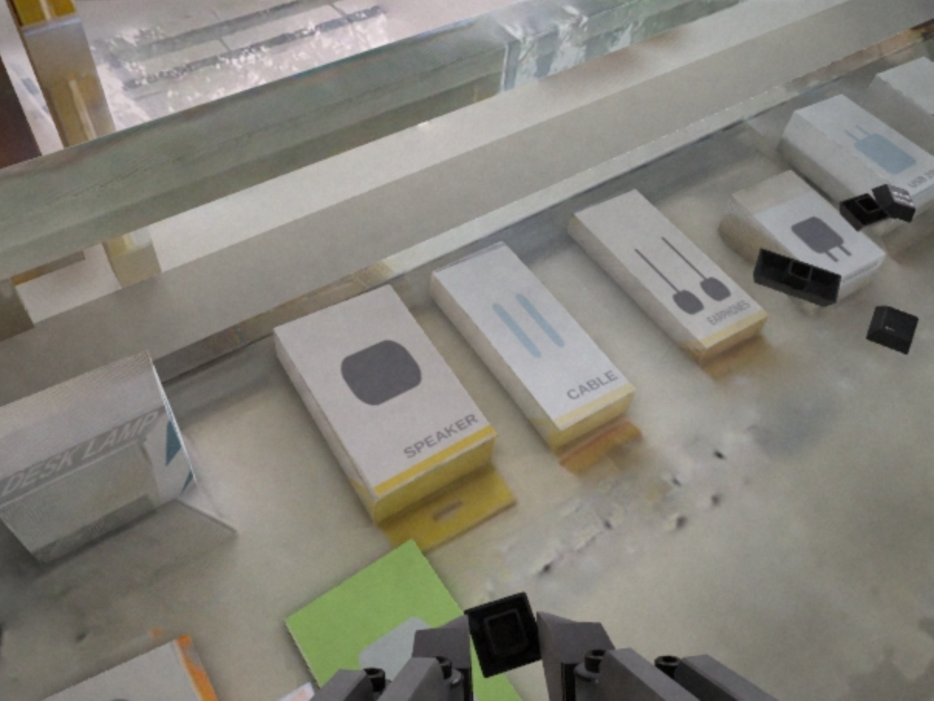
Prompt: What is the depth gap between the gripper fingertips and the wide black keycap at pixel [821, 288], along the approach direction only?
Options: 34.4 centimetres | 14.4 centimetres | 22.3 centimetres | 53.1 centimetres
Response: 14.4 centimetres

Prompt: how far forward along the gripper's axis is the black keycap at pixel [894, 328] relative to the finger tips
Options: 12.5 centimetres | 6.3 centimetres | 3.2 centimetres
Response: 12.5 centimetres

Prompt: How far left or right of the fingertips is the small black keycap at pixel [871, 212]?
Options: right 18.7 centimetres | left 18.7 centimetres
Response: right 18.7 centimetres

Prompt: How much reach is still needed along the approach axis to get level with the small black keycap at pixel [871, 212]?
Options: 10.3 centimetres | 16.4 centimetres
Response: 16.4 centimetres

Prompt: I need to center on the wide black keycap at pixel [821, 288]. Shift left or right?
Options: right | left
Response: right

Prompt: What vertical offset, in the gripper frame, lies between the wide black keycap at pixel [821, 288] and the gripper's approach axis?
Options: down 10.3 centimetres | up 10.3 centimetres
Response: up 10.3 centimetres

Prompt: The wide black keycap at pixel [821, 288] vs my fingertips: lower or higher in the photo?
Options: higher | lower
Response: higher

